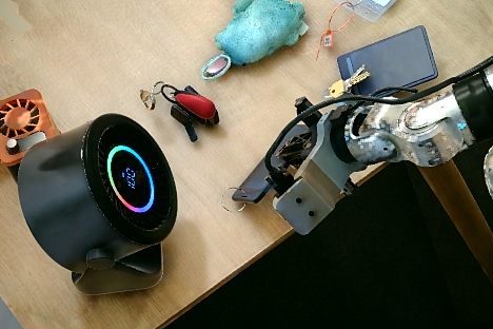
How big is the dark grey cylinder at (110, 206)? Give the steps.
Real size ~ 16.4 cm
Endpoints: (35, 240), (174, 179)
Size in the image = sqrt((174 - 35)**2 + (240 - 179)**2) = 152 px
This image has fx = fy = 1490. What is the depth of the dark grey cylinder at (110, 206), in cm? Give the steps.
Depth = focal length * real size / size in the image = 1490 * 16.4 / 152 = 160.8 cm
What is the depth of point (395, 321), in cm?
239.1
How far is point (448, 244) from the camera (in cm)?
244.3
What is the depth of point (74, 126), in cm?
172.5
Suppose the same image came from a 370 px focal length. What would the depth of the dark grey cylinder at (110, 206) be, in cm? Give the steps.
Depth = focal length * real size / size in the image = 370 * 16.4 / 152 = 39.9 cm
